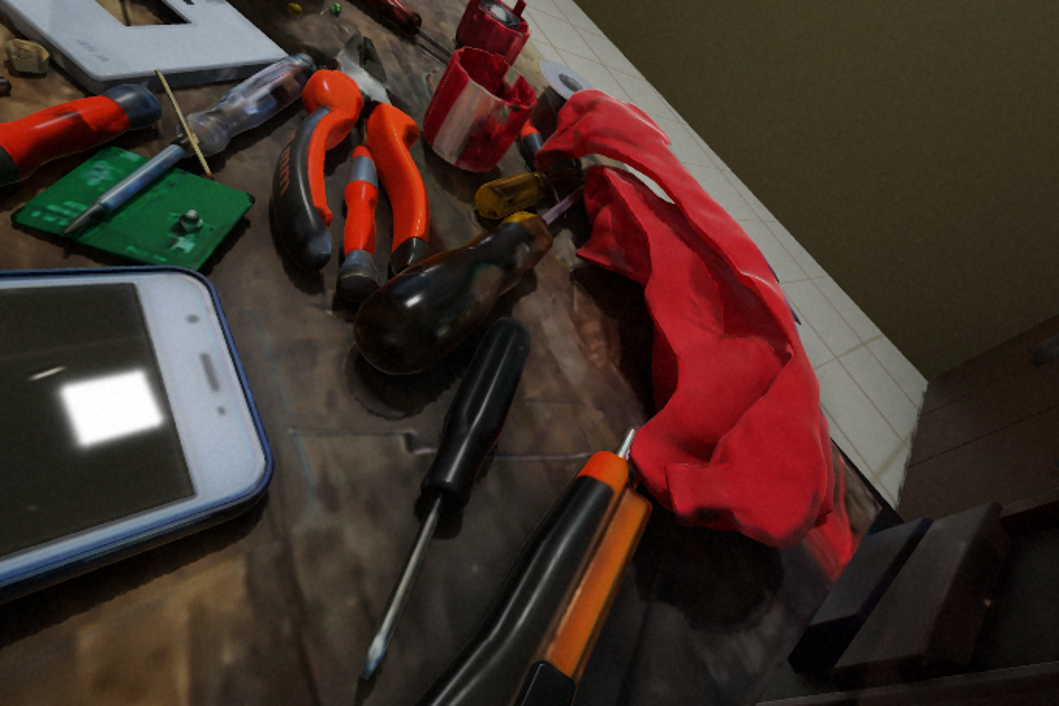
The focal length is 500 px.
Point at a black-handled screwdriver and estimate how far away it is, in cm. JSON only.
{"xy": [492, 394], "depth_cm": 17.9}
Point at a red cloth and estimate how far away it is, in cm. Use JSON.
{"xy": [737, 411], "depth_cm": 22.0}
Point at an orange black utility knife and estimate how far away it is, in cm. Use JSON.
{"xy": [523, 683], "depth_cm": 12.7}
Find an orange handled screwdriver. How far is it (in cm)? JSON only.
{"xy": [103, 115], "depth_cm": 16.9}
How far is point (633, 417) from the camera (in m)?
0.240
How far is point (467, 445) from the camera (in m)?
0.164
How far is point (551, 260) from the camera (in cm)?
28.2
